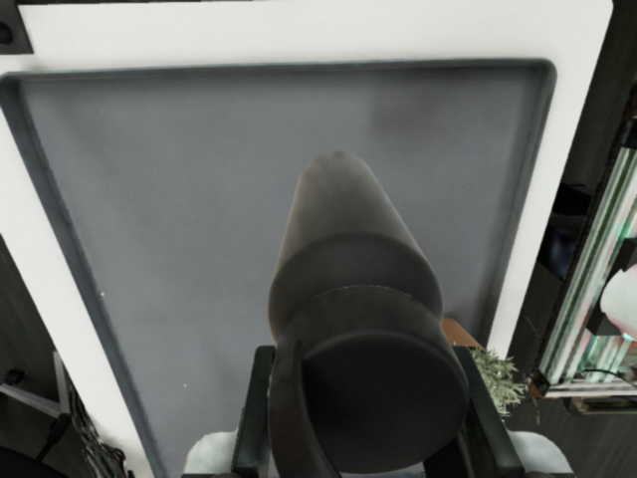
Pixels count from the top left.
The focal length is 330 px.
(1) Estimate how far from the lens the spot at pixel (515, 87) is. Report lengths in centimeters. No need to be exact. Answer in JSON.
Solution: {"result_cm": 39}
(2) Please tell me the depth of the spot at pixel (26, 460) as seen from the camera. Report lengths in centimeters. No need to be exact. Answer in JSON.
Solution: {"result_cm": 116}
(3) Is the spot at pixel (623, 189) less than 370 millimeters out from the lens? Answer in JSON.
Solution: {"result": false}
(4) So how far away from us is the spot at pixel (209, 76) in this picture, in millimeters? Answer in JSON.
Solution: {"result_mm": 376}
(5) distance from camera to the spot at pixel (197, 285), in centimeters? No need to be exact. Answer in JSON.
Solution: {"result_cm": 50}
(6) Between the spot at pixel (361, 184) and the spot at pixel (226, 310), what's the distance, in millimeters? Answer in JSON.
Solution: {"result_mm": 393}
